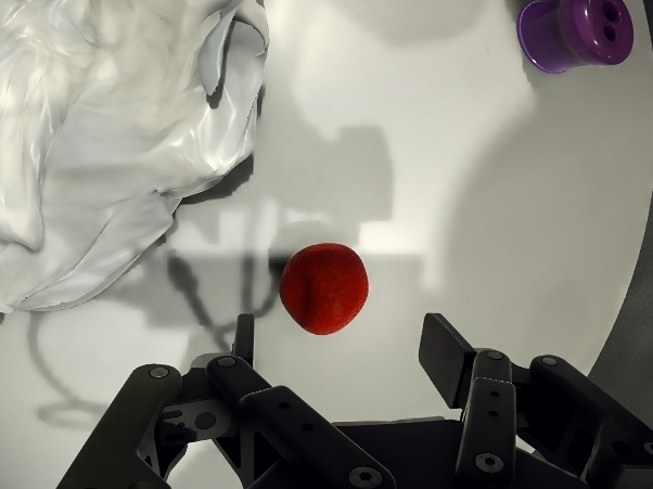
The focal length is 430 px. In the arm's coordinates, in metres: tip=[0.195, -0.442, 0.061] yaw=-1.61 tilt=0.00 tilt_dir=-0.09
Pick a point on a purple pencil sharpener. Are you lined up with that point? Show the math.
Purple pencil sharpener: pixel (536, 41)
Spot straight below the gripper: (331, 310)
Error right in the image ≈ 0.120 m
Error up in the image ≈ 0.142 m
Image right, in the arm's axes = (cos(yaw), sin(yaw)) = (cos(-1.61), sin(-1.61)) = (-0.039, -0.999)
Image up, in the arm's axes = (-sin(yaw), cos(yaw)) = (0.999, -0.039)
Move = error right × image right + error up × image up = 0.120 × (-0.039, -0.999) + 0.142 × (0.999, -0.039) = (0.137, -0.125) m
Goal = tip + move = (0.195, -0.442) + (0.137, -0.125) = (0.332, -0.567) m
Distance to move = √(0.137² + (-0.125)²) = 0.185 m
Lined up (within 0.02 m)? 0.185 ≥ 0.02, so no
